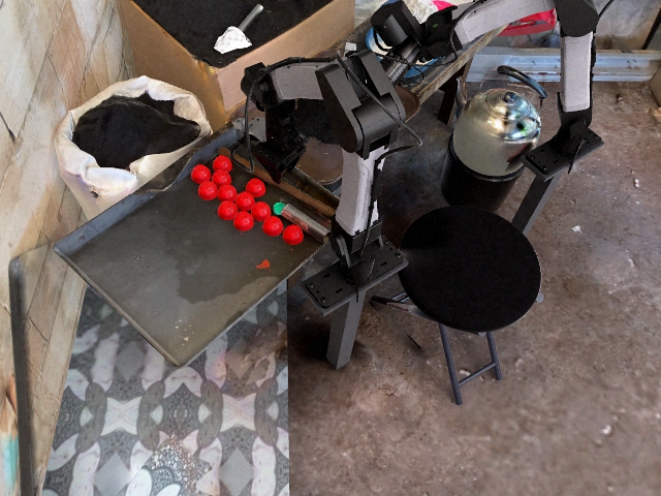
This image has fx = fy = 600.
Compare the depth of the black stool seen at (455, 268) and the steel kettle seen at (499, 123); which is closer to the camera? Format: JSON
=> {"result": "black stool"}
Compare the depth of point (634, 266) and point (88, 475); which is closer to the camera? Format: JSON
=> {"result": "point (88, 475)"}
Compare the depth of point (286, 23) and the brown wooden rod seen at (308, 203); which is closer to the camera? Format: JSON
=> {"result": "brown wooden rod seen at (308, 203)"}
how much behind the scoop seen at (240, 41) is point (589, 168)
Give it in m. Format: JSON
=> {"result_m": 0.55}
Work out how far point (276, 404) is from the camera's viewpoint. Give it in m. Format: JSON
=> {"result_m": 1.35}
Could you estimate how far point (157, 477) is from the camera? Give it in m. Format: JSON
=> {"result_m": 1.24}
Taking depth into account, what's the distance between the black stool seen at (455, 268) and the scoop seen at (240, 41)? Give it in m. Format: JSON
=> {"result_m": 0.70}
